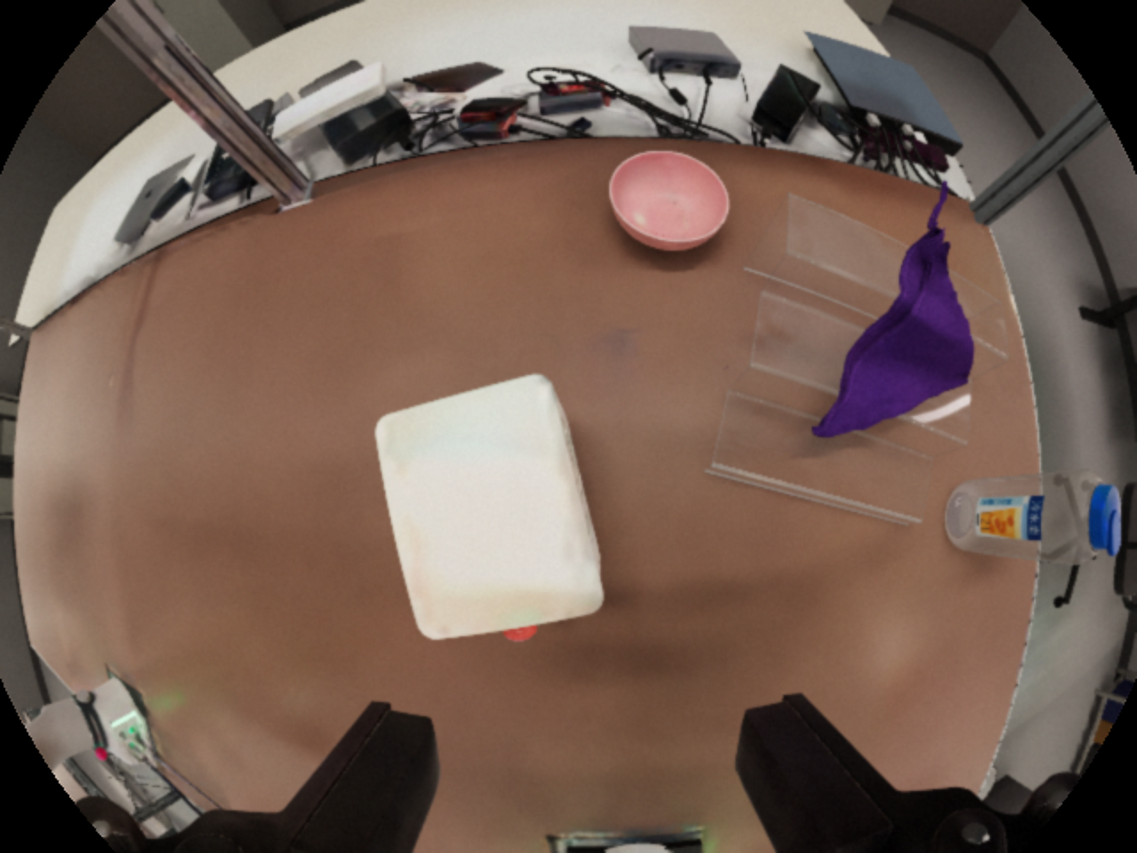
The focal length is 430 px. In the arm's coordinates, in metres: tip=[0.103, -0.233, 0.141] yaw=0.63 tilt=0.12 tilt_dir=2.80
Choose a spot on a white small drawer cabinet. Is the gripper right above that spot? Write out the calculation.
White small drawer cabinet: pixel (501, 560)
Where the gripper would land: (594, 575)
Error right in the picture ≈ -0.062 m
Error up in the picture ≈ 0.008 m
Picture right, in the arm's axes = (cos(yaw), sin(yaw)) = (cos(0.63), sin(0.63)) = (0.808, 0.589)
Picture up, in the arm's axes = (-sin(yaw), cos(yaw)) = (-0.589, 0.808)
Move = error right × picture right + error up × picture up = -0.062 × (0.808, 0.589) + 0.008 × (-0.589, 0.808) = (-0.055, -0.030) m
New position = tip + move = (0.103, -0.233) + (-0.055, -0.030) = (0.048, -0.263) m
Distance to move = √((-0.055)² + (-0.030)²) = 0.063 m
Lined up (within 0.02 m)? 0.063 ≥ 0.02, so no
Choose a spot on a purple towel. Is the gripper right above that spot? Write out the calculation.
Purple towel: pixel (914, 366)
Where the gripper would land: (594, 575)
Error right in the picture ≈ 0.313 m
Error up in the picture ≈ 0.161 m
Picture right, in the arm's axes = (cos(yaw), sin(yaw)) = (cos(0.63), sin(0.63)) = (0.808, 0.589)
Picture up, in the arm's axes = (-sin(yaw), cos(yaw)) = (-0.589, 0.808)
Move = error right × picture right + error up × picture up = 0.313 × (0.808, 0.589) + 0.161 × (-0.589, 0.808) = (0.158, 0.314) m
New position = tip + move = (0.103, -0.233) + (0.158, 0.314) = (0.261, 0.081) m
Distance to move = √(0.158² + 0.314²) = 0.352 m
Lined up (within 0.02 m)? 0.352 ≥ 0.02, so no
